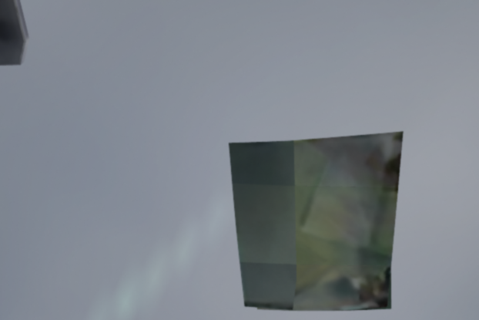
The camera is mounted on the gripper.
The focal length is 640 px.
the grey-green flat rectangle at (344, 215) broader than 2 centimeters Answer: Yes.
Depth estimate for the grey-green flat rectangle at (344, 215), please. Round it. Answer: 15 centimeters.
